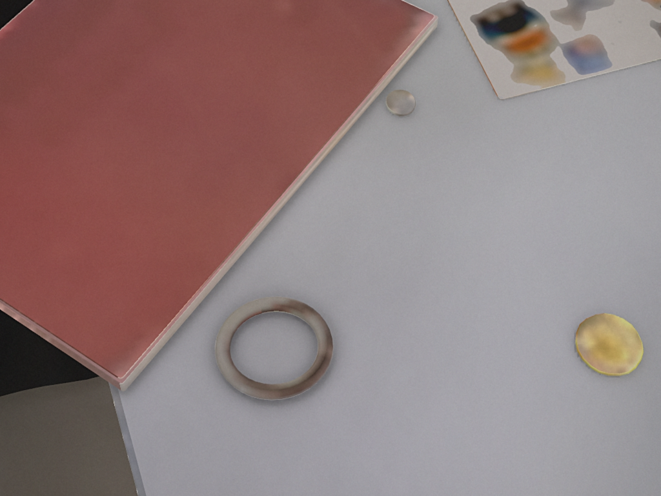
[INFO] estimated depth of the yellow oval disc near 610,339: 786 mm.
[INFO] greater camera distance (the ring near 256,389, the small grey disc near 406,103): The small grey disc.
[INFO] Distance (the ring near 256,389, the small grey disc near 406,103): 259 mm.
[INFO] camera-to-point 577,336 distance: 787 mm.
[INFO] camera proximity point 574,7 vs point 614,316: Point 614,316.
[INFO] straight-line distance the yellow oval disc near 610,339 to point 577,336: 21 mm.
[INFO] point 75,19 depth value: 915 mm.
[INFO] point 167,164 depth from viewpoint: 842 mm.
